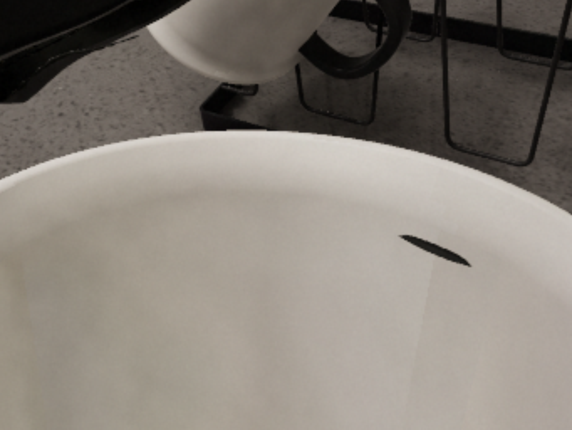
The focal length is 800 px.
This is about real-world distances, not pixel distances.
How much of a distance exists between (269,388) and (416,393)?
0.029 m

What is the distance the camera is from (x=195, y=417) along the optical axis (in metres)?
0.157

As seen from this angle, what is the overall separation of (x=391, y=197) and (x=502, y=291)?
0.87 inches

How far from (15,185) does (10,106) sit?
16.04 inches

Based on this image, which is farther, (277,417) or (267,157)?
(277,417)

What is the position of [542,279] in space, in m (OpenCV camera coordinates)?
(0.035, 0.009, 0.115)

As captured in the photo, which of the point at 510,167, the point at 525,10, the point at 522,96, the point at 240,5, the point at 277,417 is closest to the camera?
the point at 277,417

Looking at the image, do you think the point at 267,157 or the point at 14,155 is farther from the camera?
the point at 14,155

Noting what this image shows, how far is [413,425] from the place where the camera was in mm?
146

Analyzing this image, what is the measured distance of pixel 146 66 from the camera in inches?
20.03

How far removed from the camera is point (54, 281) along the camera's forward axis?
0.124m

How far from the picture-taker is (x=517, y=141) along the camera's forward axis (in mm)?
423

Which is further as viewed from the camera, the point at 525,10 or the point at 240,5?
the point at 525,10

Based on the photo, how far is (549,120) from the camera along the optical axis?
432 millimetres

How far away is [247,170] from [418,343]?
0.041 meters

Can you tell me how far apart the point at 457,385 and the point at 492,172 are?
0.288 m

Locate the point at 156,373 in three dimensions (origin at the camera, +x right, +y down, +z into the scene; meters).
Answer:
(-0.024, 0.030, 0.148)

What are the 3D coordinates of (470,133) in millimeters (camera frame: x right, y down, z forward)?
(95, -42, 431)

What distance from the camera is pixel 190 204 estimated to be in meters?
0.133

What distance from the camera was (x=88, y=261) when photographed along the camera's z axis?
0.128 metres

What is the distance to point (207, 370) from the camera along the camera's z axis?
0.152m

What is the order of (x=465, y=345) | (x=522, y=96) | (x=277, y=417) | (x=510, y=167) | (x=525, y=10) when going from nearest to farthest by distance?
(x=465, y=345) → (x=277, y=417) → (x=510, y=167) → (x=522, y=96) → (x=525, y=10)
